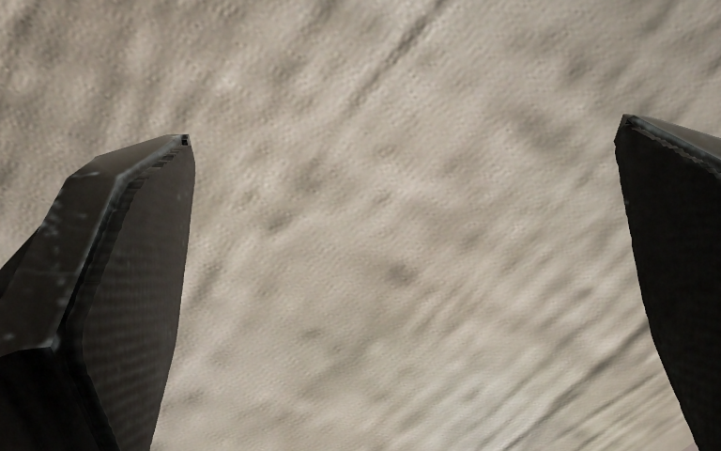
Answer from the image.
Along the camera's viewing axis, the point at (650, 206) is 9.1 cm out.
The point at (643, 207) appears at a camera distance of 9.3 cm.
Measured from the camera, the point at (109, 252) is 6.7 cm away.
